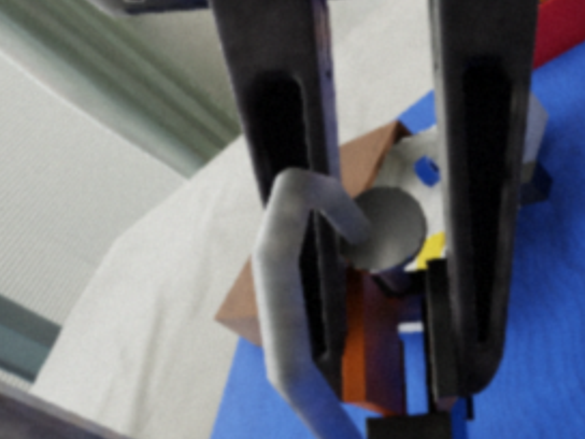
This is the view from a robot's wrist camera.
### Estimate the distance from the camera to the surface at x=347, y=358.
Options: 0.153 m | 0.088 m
0.088 m

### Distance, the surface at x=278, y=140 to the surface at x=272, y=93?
0.008 m

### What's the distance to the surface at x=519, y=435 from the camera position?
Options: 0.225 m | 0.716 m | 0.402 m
0.225 m

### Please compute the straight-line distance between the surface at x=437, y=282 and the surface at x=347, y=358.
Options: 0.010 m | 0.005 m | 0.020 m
0.020 m

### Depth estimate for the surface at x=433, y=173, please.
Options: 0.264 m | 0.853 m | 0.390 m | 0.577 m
0.390 m

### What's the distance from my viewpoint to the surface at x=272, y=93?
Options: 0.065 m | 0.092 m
0.092 m

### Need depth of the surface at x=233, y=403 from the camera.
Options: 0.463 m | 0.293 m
0.463 m

